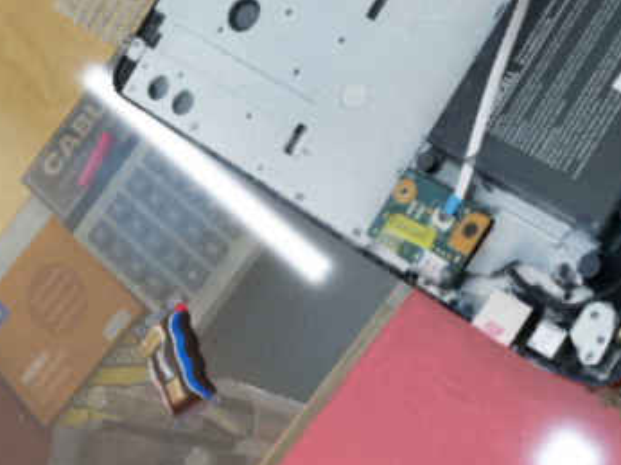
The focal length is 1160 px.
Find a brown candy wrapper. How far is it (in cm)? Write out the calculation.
Position in the image: (187, 386)
Edges: (149, 372), (199, 348)
Apparent span = sqrt((199 - 149)**2 + (372 - 348)**2) = 55 px
True span ~ 2.0 cm
Distance from the camera = focal length * true span / apparent span = 1160 * 2.0 / 55 = 42.2 cm
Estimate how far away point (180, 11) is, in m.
0.449
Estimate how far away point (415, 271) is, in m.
0.373
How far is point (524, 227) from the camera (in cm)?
36.5
